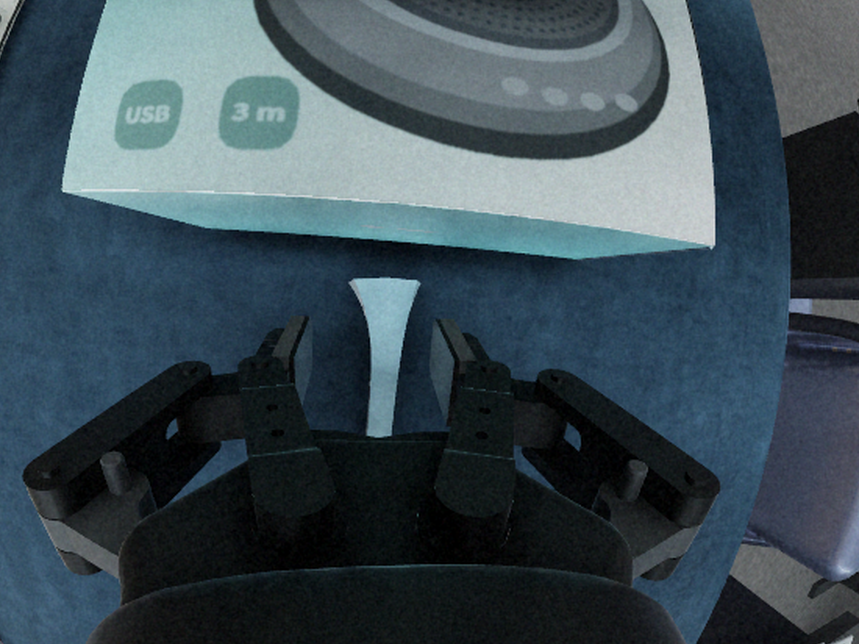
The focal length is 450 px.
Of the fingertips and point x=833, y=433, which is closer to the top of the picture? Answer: The fingertips are nearer the top of the picture than point x=833, y=433.
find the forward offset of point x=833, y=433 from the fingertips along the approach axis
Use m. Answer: Something like 0.031m.
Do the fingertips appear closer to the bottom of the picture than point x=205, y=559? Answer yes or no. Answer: No.
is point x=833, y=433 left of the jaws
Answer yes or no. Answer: No
